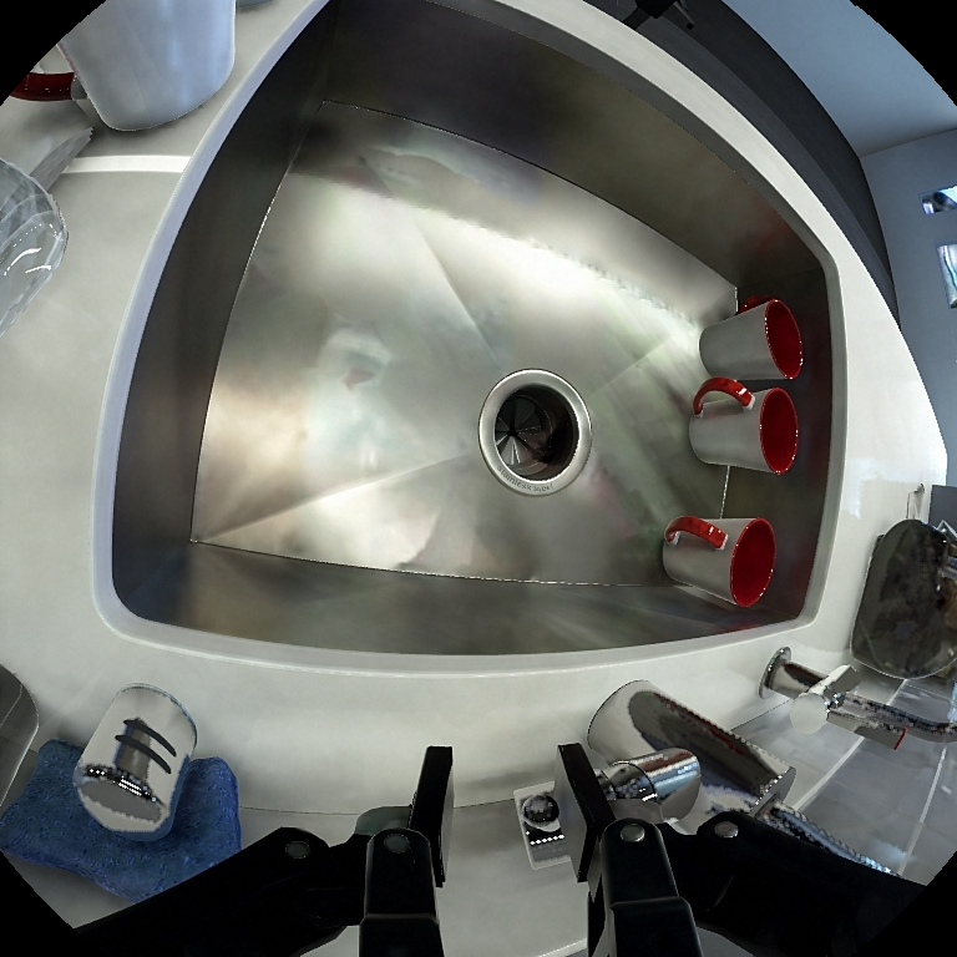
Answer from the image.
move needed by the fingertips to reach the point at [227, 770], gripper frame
About 116mm left, 40mm down and 29mm forward.
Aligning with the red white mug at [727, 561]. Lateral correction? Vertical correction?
224mm right and 22mm up, then it's aligned.
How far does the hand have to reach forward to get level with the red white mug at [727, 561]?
235mm.
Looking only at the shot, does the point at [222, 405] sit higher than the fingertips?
Yes.
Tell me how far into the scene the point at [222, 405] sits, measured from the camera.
Estimated at 266mm.
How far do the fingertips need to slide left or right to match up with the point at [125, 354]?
That's 147mm left.
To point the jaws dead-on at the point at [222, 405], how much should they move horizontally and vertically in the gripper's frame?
The move is 197mm left and 149mm up.
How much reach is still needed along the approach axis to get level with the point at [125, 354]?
10mm from the fingertips.
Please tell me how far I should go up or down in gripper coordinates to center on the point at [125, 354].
Go 134mm up.
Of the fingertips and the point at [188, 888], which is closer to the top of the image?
The fingertips are nearer the top of the image than the point at [188, 888].
